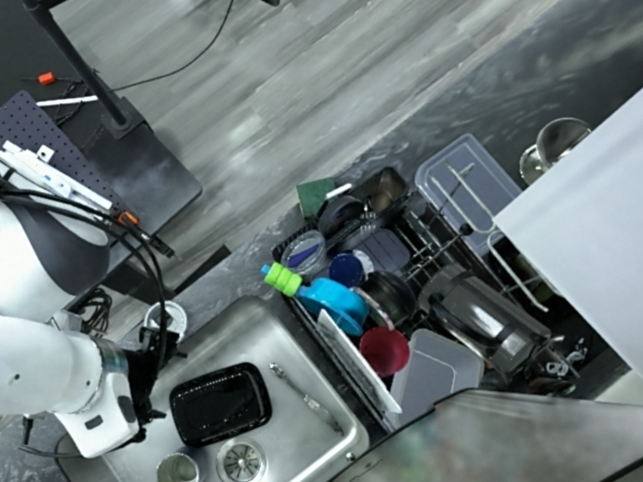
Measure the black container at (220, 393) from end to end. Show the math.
True span ≈ 23.1 cm
Endpoints: (173, 420), (267, 389)
Span in the image = sqrt((267 - 173)^2 + (420 - 389)^2) = 99 px
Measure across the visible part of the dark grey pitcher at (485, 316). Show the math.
True span ≈ 19.1 cm
Endpoints: (436, 273), (533, 358)
Span in the image = sqrt((533 - 436)^2 + (358 - 273)^2) = 129 px
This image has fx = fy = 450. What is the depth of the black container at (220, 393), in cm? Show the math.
Depth = focal length * true span / span in the image = 450 * 23.1 / 99 = 105.0 cm
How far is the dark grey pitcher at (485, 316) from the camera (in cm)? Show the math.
Depth = focal length * true span / span in the image = 450 * 19.1 / 129 = 66.6 cm
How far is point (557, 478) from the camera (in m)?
0.220
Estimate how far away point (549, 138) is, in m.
0.848
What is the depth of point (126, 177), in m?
1.041
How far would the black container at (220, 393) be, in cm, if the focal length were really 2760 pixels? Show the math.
Depth = focal length * true span / span in the image = 2760 * 23.1 / 99 = 644.0 cm
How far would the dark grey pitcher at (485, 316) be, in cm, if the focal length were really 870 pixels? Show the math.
Depth = focal length * true span / span in the image = 870 * 19.1 / 129 = 128.8 cm
